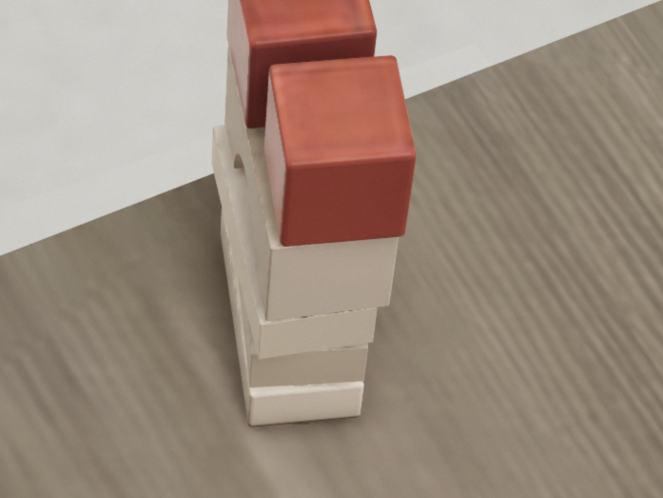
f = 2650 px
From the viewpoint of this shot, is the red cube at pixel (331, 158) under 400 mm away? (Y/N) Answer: N
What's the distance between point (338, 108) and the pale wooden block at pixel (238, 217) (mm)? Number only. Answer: 66
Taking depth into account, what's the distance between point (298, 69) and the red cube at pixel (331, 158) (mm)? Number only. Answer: 25
